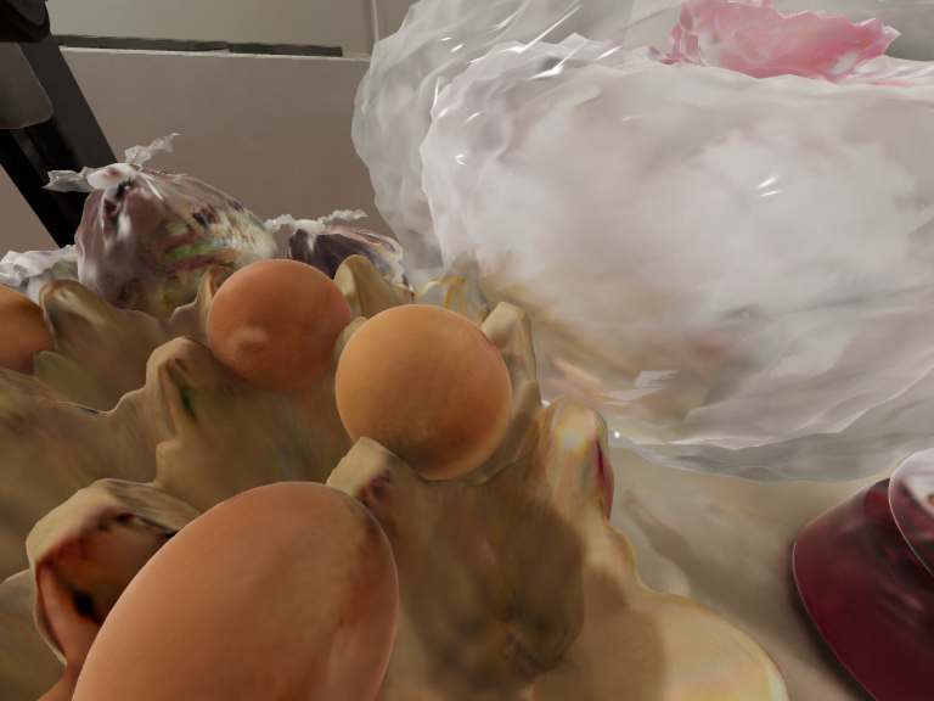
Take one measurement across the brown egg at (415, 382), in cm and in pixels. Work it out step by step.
True size ≈ 4.3 cm
Edge pixels: (344, 347), (507, 428)
Size in pixels = √((507 − 344)² + (428 − 347)²) = 182 px
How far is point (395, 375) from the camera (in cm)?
7.4
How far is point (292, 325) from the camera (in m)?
0.100
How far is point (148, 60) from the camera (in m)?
1.257
